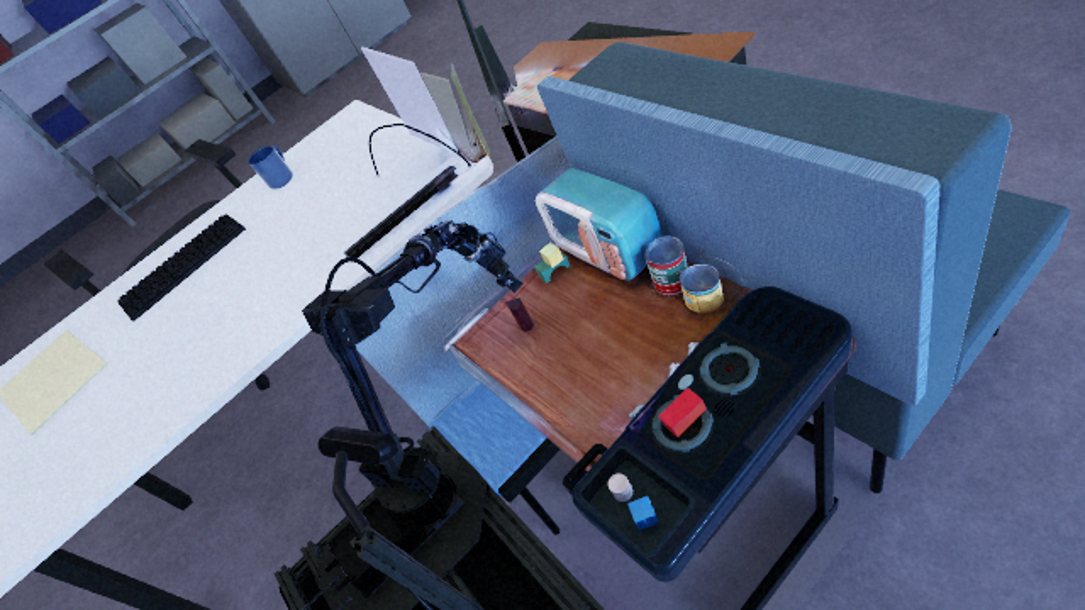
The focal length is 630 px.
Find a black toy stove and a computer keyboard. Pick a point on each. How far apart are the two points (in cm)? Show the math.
Black toy stove: at (756, 377), depth: about 92.1 cm
Computer keyboard: at (207, 243), depth: about 169.6 cm
Difference across the image: about 124.0 cm
Depth difference = 169.6 - 92.1 = 77.5 cm
Total distance = sqrt(difference across the image^2 + depth difference^2) = sqrt(124.0^2 + 77.5^2) = 146.2 cm
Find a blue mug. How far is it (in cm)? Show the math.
Pixel: (267, 166)
Opposite edges: (257, 149), (287, 184)
Size in the image = sqrt((287 - 257)^2 + (184 - 149)^2) = 46 px
Physical size: about 12.7 cm
Depth = focal length * physical size / size in the image = 630 * 12.7 / 46 = 173.9 cm
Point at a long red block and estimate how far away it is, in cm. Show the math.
Pixel: (677, 422)
Opposite edges: (666, 428), (698, 396)
Size in the image = sqrt((698 - 666)^2 + (428 - 396)^2) = 45 px
Physical size: about 6.3 cm
Depth = focal length * physical size / size in the image = 630 * 6.3 / 45 = 88.2 cm
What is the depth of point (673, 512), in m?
0.87
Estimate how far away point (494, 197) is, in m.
1.35
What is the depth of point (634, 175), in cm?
109.8
